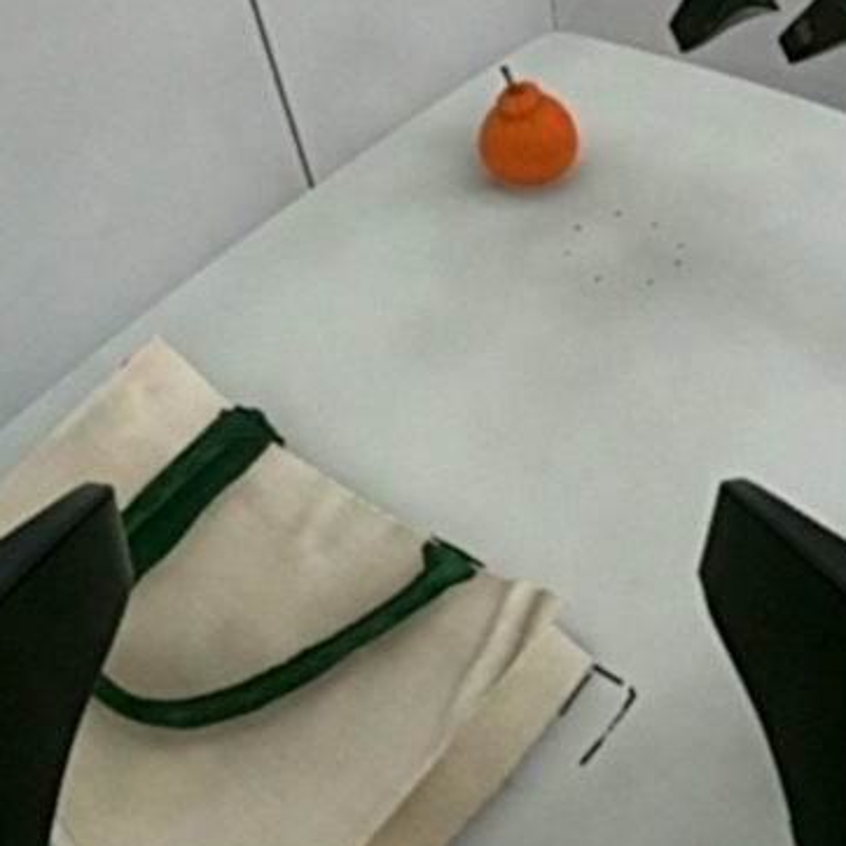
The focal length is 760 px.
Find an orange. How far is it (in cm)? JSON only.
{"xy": [529, 136], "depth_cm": 56.0}
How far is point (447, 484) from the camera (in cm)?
41.8
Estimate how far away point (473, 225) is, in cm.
58.0
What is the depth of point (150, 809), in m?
0.279
